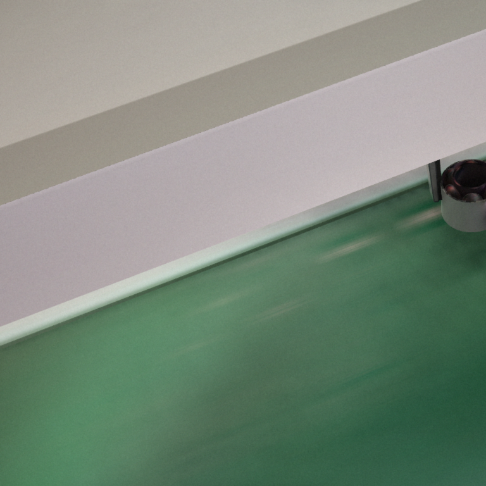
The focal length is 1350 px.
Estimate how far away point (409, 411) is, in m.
0.919
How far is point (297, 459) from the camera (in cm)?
90.1
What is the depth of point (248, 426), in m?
0.923
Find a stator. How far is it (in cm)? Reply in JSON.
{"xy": [476, 197], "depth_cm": 97.0}
